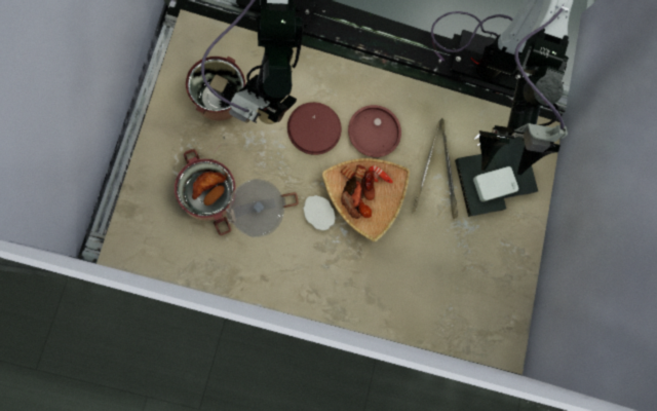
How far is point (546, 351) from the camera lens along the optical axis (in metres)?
1.31

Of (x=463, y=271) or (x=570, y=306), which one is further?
(x=463, y=271)

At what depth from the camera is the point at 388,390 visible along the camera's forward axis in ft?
6.84

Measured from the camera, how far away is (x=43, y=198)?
1.10 meters

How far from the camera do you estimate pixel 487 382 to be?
454mm

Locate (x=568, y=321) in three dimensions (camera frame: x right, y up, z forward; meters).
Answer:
(0.555, -0.267, 1.255)

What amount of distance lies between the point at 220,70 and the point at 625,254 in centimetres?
102.9

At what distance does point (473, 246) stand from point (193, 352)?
1.15 m

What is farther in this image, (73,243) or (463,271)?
(463,271)

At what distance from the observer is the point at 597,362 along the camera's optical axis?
3.660 feet

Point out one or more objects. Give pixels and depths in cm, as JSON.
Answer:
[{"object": "white flat box", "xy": [500, 178], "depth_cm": 142.2}, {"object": "clear lid", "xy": [263, 216], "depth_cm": 135.7}, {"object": "woven food basket", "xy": [384, 212], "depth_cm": 140.1}, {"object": "red pot", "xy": [184, 177], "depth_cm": 133.4}, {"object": "dusty red round lid", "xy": [318, 120], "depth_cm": 142.6}, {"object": "dusty red round disc", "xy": [375, 120], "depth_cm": 144.9}]

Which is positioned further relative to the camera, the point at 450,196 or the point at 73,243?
the point at 450,196

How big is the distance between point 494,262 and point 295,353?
37.25 inches

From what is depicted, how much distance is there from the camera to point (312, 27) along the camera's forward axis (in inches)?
58.21

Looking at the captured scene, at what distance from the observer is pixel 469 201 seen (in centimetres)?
142.6

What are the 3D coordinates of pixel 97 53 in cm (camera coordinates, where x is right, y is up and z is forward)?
(-49.8, 32.6, 116.6)

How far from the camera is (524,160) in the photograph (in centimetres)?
121.0

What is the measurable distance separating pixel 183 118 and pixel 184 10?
0.30 meters
